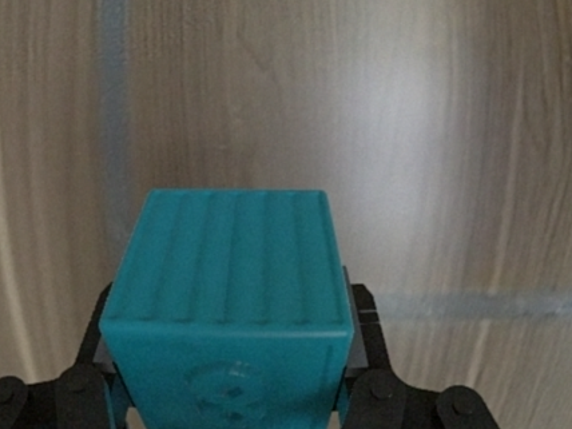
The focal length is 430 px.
### which of the point at (464,122) and the teal cube at (265,342) does the camera see from farther away
A. the teal cube at (265,342) B. the point at (464,122)
B. the point at (464,122)

### For this image, determine the depth of the point at (325,198).
A. 586 mm B. 1280 mm C. 269 mm D. 123 mm
D. 123 mm

### Estimate, in the real 3D scene, the distance from the teal cube at (265,342) to the point at (128,344).
A. 14 mm B. 30 mm
B. 30 mm

### Say the depth of the point at (158,357).
A. 57 mm B. 23 mm C. 89 mm D. 37 mm
C. 89 mm

### Determine the distance from the point at (503,202) to the point at (325,198).
A. 85 mm B. 176 mm
B. 176 mm

